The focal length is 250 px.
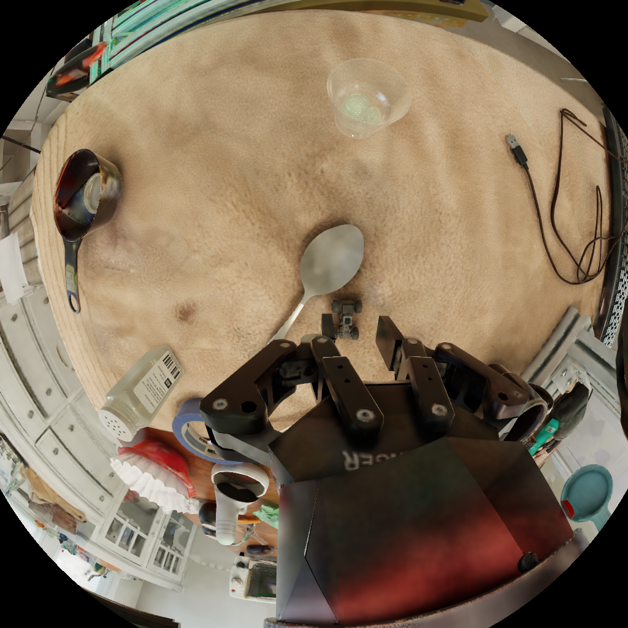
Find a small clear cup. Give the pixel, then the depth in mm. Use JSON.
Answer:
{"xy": [386, 80], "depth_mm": 106}

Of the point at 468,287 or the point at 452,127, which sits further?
the point at 468,287

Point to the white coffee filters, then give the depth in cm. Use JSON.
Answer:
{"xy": [161, 487], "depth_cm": 30.6}

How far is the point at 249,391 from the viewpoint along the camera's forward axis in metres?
0.08

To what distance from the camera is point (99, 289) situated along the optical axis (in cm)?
20.9

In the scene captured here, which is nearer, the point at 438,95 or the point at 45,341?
the point at 438,95

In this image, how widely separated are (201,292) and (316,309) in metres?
0.11

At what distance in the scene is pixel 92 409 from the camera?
1.04m

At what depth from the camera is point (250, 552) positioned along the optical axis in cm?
51.2

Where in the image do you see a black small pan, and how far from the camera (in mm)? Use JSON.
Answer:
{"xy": [86, 164], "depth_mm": 137}

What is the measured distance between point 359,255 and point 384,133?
10.7cm

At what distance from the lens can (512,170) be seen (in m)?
0.16

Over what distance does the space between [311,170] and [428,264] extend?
0.417 ft

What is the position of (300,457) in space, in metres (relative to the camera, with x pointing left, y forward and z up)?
(0.004, 0.062, -0.040)

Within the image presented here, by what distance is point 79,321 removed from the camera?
0.23m

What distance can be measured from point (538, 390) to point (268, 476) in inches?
15.87

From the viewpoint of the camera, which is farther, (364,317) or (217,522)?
(217,522)

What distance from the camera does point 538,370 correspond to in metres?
0.23

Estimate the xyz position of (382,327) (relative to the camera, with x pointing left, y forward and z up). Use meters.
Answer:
(-0.044, 0.156, -0.009)

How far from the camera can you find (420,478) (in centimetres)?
3.4

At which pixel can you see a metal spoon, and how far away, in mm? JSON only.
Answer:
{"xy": [333, 260], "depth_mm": 198}

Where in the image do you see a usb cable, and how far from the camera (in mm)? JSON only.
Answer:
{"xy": [513, 145], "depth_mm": 144}
